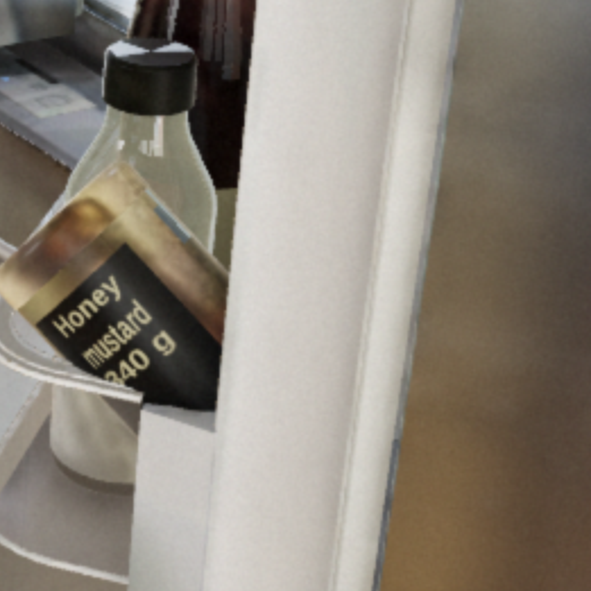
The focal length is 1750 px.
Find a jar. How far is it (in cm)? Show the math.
Pixel: (139, 322)
Edges: (97, 377), (219, 264)
Apparent size = √((219 - 97)² + (377 - 264)²) = 166 px
True size ≈ 5.0 cm
Depth = focal length · true size / apparent size = 1750 · 5.0 / 166 = 52.7 cm
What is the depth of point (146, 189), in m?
0.537
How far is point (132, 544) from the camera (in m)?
0.535
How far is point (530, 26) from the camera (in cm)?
39.4
